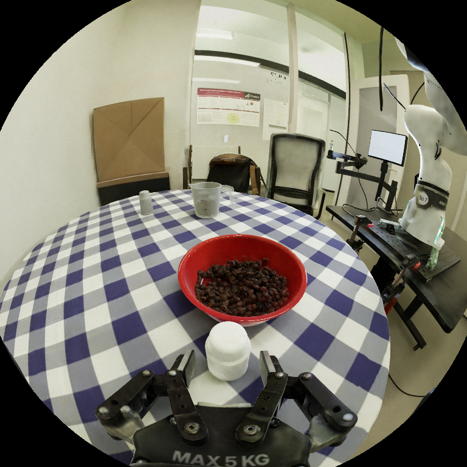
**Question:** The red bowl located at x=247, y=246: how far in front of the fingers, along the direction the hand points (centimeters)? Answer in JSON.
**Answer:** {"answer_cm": 13.5}

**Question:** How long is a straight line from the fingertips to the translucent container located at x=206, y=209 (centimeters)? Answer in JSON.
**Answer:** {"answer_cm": 36.8}

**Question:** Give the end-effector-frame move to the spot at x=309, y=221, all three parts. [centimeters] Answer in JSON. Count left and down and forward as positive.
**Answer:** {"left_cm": -22.8, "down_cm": -19.0, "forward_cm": 32.1}

